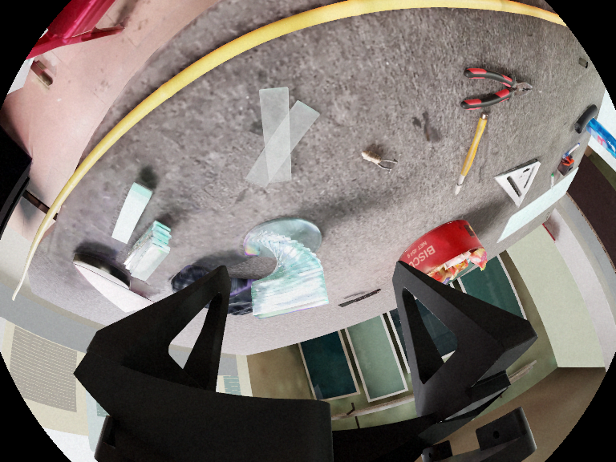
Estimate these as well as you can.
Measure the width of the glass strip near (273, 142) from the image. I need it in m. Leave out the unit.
0.027

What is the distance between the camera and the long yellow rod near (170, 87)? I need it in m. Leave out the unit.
0.151

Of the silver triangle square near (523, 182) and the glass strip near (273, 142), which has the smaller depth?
glass strip

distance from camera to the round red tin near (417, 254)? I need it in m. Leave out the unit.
0.492

